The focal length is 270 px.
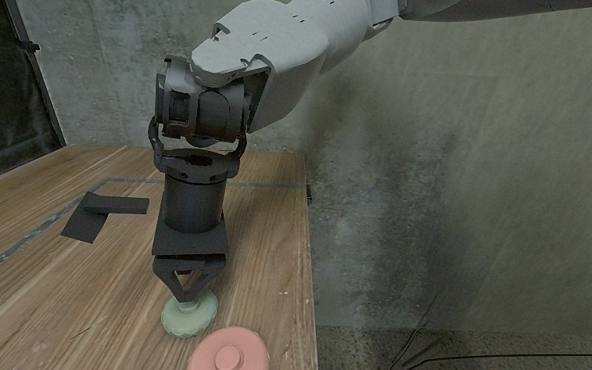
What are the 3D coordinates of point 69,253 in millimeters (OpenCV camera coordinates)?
(-361, 110, 423)

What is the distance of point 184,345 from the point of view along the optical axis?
307 mm

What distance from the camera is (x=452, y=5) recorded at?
1.244 feet

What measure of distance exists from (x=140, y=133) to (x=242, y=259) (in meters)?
0.638

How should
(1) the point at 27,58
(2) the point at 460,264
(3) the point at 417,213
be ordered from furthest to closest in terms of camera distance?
(2) the point at 460,264, (3) the point at 417,213, (1) the point at 27,58

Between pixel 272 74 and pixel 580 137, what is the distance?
3.608ft

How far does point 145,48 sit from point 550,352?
1993 mm

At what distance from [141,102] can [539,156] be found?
4.163ft

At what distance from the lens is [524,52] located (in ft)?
2.381

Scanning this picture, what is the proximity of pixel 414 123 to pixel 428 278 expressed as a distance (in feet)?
2.254

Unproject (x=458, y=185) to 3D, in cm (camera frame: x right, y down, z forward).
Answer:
(56.2, 0.3, 91.7)

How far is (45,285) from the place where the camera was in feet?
1.208

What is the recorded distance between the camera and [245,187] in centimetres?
64.1

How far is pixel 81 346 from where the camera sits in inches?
11.81

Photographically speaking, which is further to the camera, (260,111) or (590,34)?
(590,34)

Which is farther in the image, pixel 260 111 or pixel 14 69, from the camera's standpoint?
pixel 14 69

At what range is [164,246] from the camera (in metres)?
0.234

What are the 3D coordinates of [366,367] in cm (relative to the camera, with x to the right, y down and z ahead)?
(29.4, 76.2, 111.2)

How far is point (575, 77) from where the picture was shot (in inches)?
29.71

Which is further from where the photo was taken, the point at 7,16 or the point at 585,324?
the point at 585,324

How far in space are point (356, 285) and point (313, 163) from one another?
59.8 centimetres

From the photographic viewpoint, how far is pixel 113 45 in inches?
28.41

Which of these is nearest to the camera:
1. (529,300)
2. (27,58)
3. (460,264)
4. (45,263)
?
(45,263)
